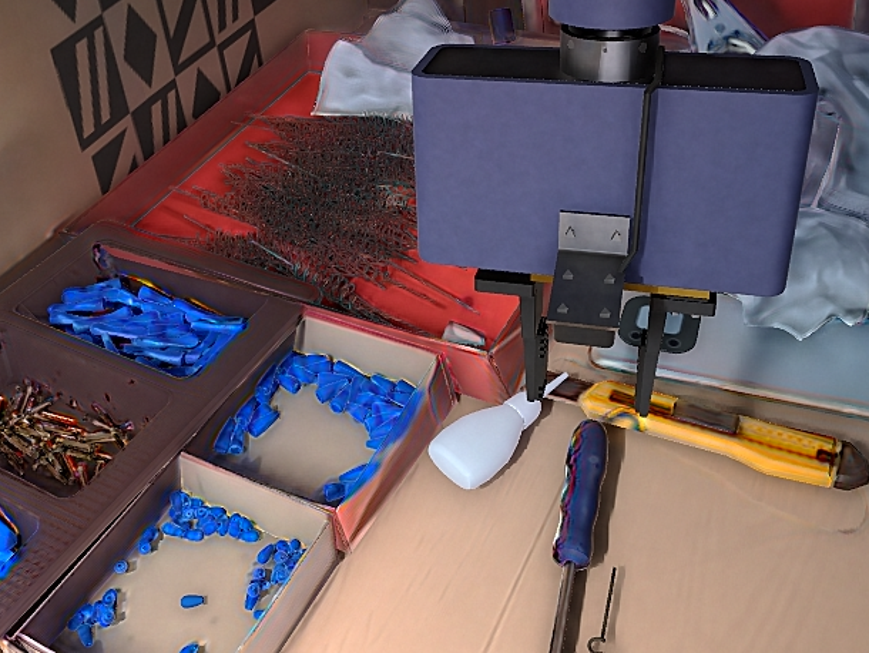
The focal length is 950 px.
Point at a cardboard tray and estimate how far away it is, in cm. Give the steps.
Location: (279, 427)
Endpoints: (275, 490), (384, 334)
Size in pixels = √((384 - 275)² + (490 - 334)²) = 190 px
True size ≈ 10.6 cm
Depth = focal length · true size / size in pixels = 950 · 10.6 / 190 = 53.0 cm
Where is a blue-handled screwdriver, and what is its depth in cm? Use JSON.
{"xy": [577, 525], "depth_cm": 45.7}
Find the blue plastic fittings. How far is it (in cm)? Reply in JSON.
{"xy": [136, 330], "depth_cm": 60.0}
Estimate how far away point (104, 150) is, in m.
0.693
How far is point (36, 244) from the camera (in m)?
0.649
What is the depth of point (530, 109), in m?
0.360
